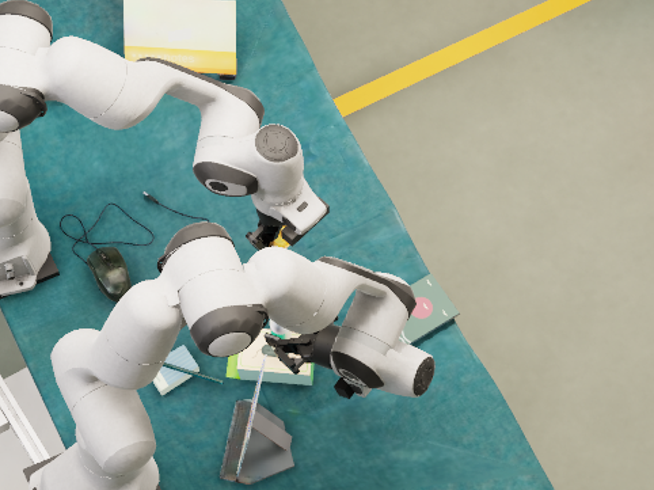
(1) what is distance of the grey stand near [250, 449] to the camera
Reply in plain English.
Solution: Depth: 4.31 m.
(2) what is distance of the black mouse near [111, 259] to the camera
Reply in plain English.
Solution: Depth: 4.46 m.
(3) what is distance of point [120, 337] to the camera
Reply in plain English.
Solution: Depth: 3.79 m.
